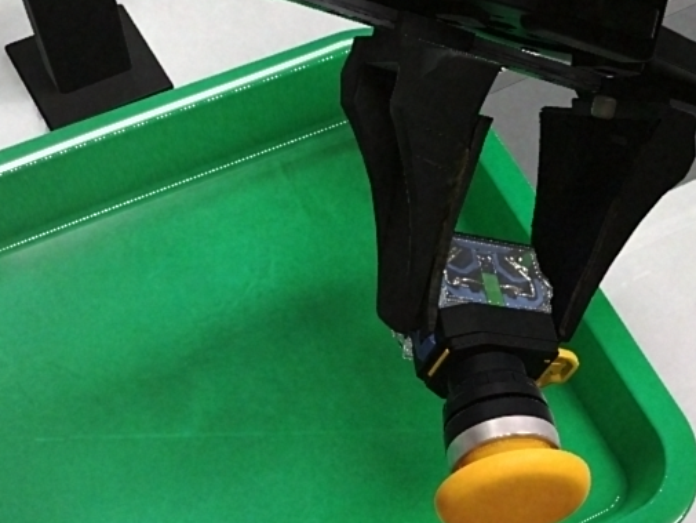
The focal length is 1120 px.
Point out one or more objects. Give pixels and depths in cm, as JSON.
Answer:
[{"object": "yellow push button switch", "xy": [489, 329], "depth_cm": 27.7}]

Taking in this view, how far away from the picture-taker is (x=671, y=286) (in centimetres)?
47.8

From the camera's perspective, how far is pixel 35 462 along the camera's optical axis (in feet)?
1.365

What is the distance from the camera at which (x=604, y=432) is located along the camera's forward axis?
1.349 ft

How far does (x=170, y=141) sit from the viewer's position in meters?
0.469

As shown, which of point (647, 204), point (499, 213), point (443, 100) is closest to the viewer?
point (443, 100)

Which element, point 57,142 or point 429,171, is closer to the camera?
point 429,171

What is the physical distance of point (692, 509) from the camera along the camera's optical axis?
424 mm

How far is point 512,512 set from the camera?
0.261 meters

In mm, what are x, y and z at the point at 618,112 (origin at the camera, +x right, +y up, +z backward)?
(72, 40, -294)

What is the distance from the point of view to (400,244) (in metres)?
0.286

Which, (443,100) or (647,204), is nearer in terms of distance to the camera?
(443,100)

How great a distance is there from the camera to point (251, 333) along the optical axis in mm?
443

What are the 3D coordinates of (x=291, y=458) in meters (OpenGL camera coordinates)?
(-0.021, -0.073, -0.414)

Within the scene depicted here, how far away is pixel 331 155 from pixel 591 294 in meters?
0.212

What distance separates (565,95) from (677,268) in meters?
1.056

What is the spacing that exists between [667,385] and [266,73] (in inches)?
8.31

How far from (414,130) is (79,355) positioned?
0.222 meters
